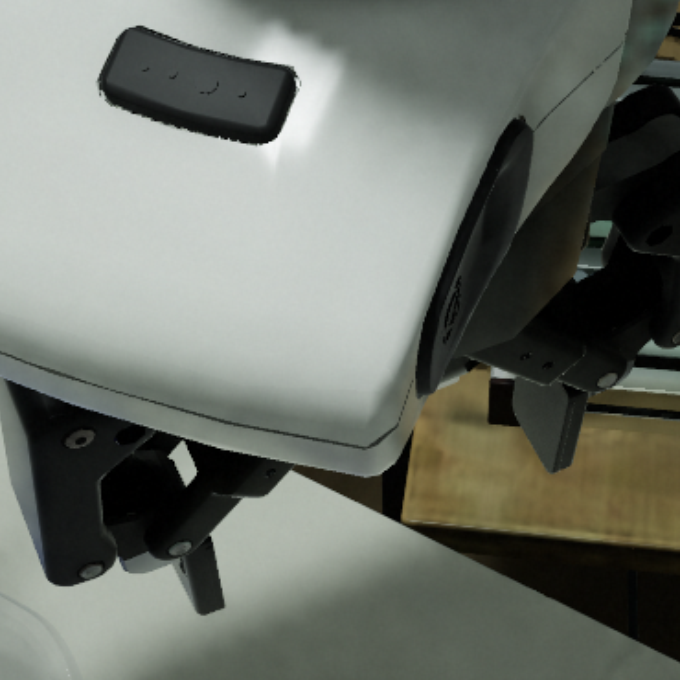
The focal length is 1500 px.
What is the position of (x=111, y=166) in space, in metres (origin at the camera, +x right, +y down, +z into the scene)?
(-0.024, -0.019, 0.163)

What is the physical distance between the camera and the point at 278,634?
500mm

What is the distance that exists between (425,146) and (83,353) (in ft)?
0.139

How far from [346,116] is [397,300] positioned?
2.2 centimetres

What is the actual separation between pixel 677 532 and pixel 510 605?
0.863ft

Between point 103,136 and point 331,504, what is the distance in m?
0.376

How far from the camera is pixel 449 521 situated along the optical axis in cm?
75.1

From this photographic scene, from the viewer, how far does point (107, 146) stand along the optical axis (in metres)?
0.164

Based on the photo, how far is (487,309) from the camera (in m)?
0.234

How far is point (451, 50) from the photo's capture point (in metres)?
0.163

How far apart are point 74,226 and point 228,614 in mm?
361

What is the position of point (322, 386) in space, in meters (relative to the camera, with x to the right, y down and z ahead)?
(-0.002, 0.005, 0.154)

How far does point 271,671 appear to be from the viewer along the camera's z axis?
19.37 inches

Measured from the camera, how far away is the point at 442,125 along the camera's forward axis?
0.528 feet

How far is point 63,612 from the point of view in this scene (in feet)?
1.672

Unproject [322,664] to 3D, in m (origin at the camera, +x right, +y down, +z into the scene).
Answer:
(-0.006, 0.107, 0.492)

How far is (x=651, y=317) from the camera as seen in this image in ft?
1.063
